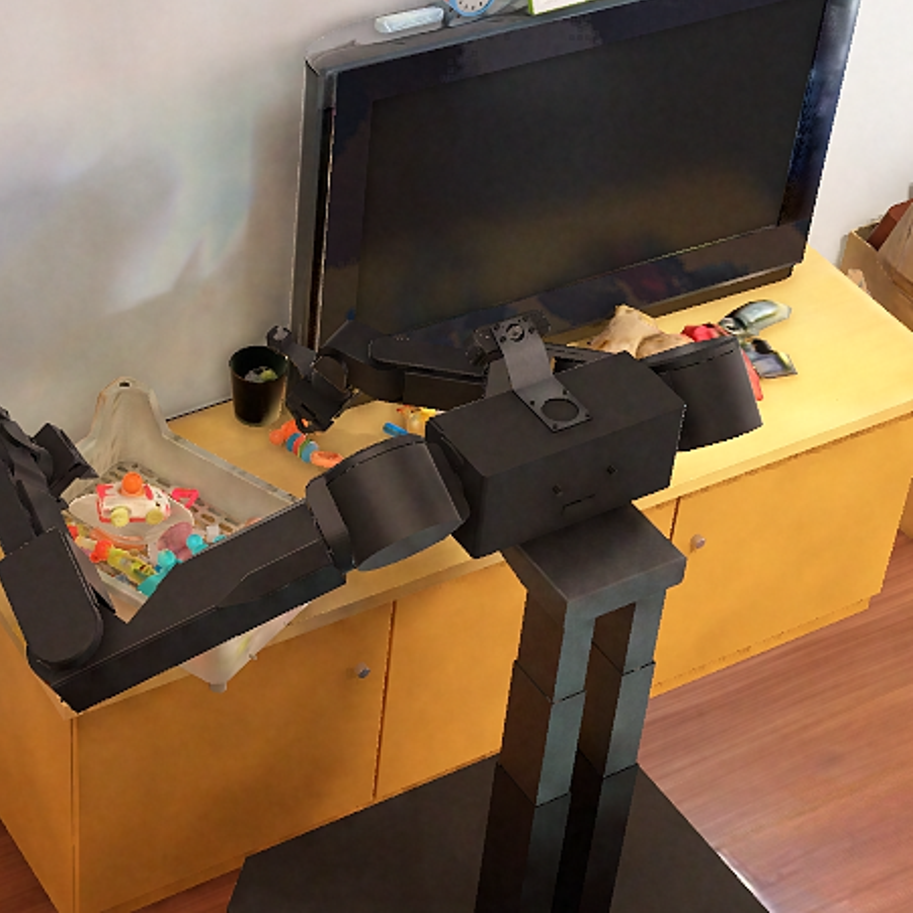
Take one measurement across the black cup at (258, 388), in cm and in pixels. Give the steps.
Physical size ≈ 11.2 cm
Edges: (258, 346), (258, 426)
Size in pixels = 426 - 346 = 80 px
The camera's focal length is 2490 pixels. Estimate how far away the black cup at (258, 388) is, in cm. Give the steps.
Depth = focal length · physical size / size in pixels = 2490 · 11.2 / 80 = 348.6 cm
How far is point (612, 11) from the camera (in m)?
3.24
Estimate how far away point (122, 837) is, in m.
3.27
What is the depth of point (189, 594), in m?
2.59
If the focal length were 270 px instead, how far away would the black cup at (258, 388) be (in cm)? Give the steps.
Depth = focal length · physical size / size in pixels = 270 · 11.2 / 80 = 37.8 cm
